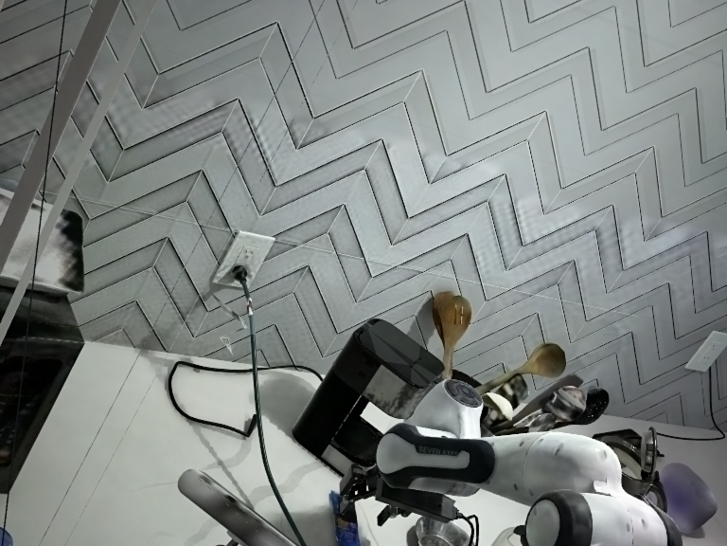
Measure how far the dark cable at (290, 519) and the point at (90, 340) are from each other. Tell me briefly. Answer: Best guess: 0.52 metres.
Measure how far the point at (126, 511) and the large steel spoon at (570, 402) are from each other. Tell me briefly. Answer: Best guess: 0.90 metres.
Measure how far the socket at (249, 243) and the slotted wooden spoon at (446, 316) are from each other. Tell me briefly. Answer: Best guess: 0.47 metres.
